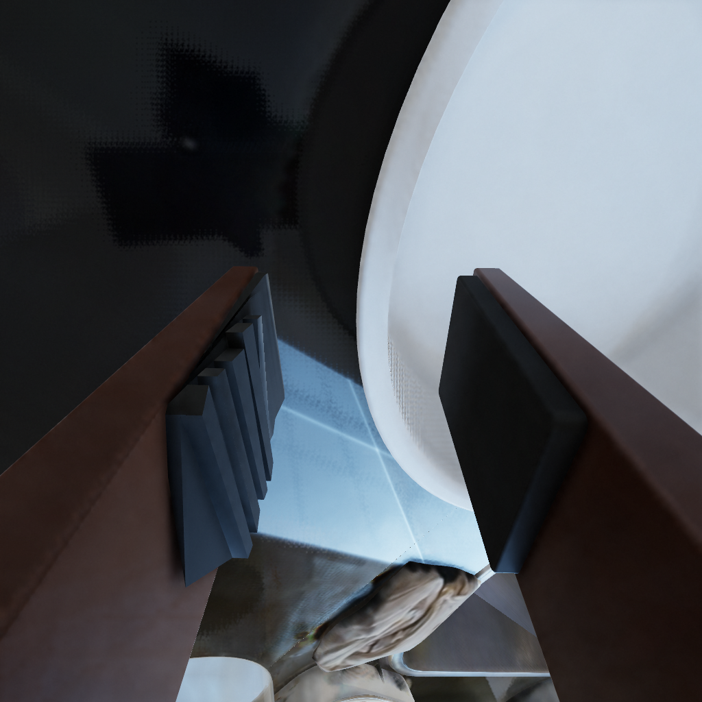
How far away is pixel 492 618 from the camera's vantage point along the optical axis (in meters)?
0.48

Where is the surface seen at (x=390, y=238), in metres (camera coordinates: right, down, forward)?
(0.007, -0.019, 0.062)

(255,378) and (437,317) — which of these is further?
(437,317)

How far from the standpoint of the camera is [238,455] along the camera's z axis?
0.04 m

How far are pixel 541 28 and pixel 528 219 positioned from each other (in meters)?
0.05

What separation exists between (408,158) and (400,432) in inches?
2.35

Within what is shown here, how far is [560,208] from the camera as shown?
0.387ft

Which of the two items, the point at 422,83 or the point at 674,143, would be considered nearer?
the point at 422,83

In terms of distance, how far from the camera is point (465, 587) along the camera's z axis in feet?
0.83

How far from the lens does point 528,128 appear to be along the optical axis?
0.336 feet

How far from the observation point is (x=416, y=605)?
239 millimetres

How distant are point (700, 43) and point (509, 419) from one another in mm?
139

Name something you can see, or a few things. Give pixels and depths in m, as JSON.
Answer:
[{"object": "beige crumpled cloth", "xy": [421, 606], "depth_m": 0.241}]

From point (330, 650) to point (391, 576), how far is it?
0.232ft

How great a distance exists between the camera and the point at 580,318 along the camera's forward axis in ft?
0.48

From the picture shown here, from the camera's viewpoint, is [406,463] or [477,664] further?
[477,664]

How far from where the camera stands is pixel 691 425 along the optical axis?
14.1 cm

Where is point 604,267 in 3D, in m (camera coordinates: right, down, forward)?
(0.095, -0.031, 0.136)
